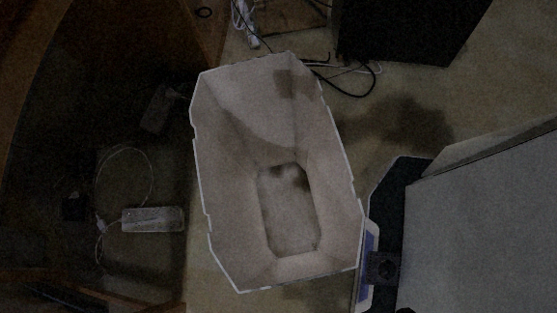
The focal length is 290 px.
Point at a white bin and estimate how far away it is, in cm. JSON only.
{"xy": [241, 142], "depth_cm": 62.8}
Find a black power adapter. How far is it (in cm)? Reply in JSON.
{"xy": [77, 210], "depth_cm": 85.1}
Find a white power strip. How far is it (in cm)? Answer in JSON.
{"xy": [158, 222], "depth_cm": 79.8}
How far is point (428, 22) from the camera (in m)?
0.657
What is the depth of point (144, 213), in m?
0.809
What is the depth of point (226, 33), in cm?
96.1
